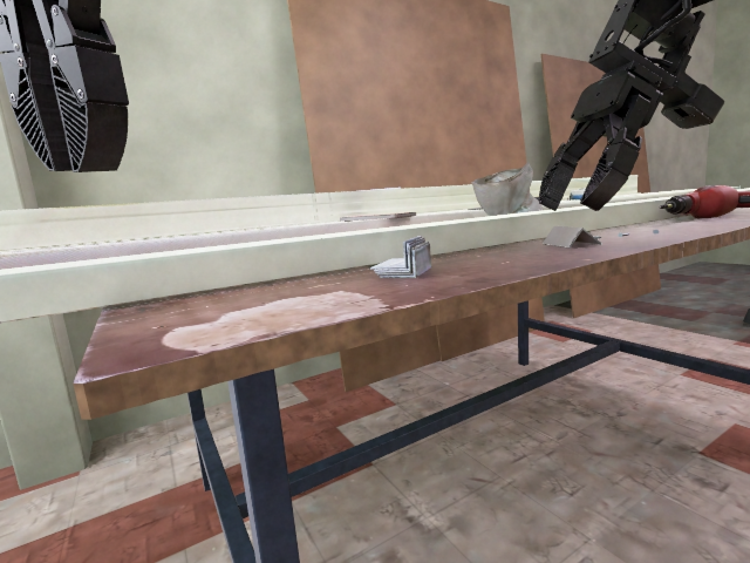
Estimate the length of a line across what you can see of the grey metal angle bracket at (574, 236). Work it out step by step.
Physical size ≈ 6.2 cm
Opposite edges: (546, 236), (595, 236)
Size in pixels = 595 - 546 = 49 px
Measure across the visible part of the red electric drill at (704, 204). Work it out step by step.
Physical size ≈ 5.6 cm
Opposite edges: (704, 186), (704, 217)
Size in pixels = 217 - 186 = 31 px
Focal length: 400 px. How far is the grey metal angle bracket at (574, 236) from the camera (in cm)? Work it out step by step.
Distance = focal length × physical size / size in pixels = 400 × 6.2 / 49 = 50.6 cm
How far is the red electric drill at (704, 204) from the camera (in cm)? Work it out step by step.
Distance = focal length × physical size / size in pixels = 400 × 5.6 / 31 = 72.3 cm
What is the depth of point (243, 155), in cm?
186.7
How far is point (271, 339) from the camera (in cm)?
22.7
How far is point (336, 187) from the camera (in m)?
1.933
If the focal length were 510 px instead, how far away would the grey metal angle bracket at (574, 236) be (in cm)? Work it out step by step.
Distance = focal length × physical size / size in pixels = 510 × 6.2 / 49 = 64.5 cm
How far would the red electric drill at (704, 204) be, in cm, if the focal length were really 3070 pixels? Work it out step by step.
Distance = focal length × physical size / size in pixels = 3070 × 5.6 / 31 = 554.6 cm
